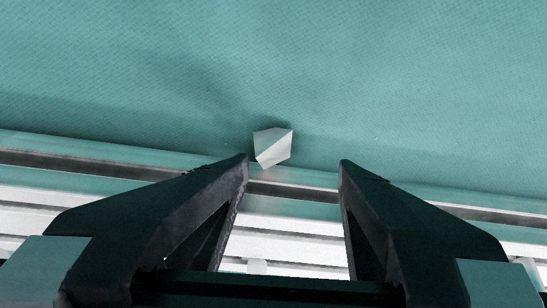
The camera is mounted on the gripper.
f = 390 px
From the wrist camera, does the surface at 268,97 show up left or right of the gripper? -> Left
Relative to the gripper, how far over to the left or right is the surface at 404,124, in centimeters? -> Right: 5 centimetres
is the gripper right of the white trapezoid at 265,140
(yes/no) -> Yes
